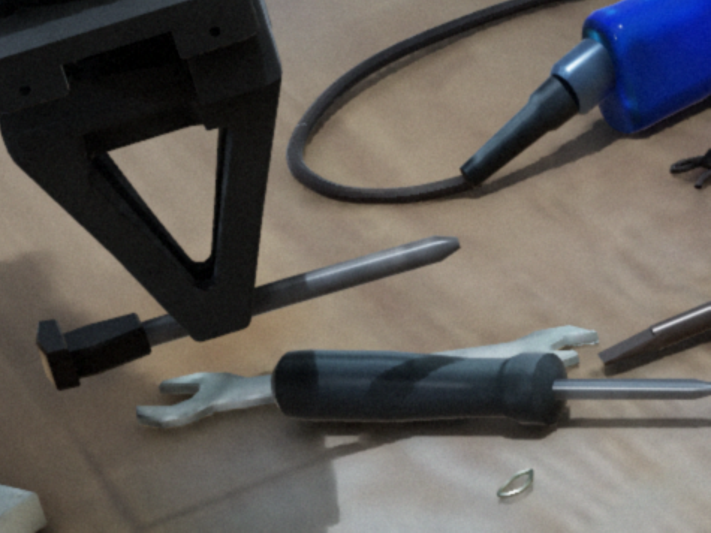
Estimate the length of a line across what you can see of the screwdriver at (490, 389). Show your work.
Actual size ~ 1.5 cm
Opposite edges: (490, 417), (491, 357)
Size in pixels = sqrt((491 - 490)**2 + (417 - 357)**2) = 60 px
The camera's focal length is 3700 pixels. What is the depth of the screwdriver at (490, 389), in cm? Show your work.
Depth = focal length * actual size / size in pixels = 3700 * 1.5 / 60 = 92.5 cm
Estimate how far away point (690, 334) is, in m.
0.94
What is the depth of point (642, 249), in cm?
100.1
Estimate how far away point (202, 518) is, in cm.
92.6
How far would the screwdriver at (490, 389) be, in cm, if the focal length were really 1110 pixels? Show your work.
Depth = focal length * actual size / size in pixels = 1110 * 1.5 / 60 = 27.8 cm
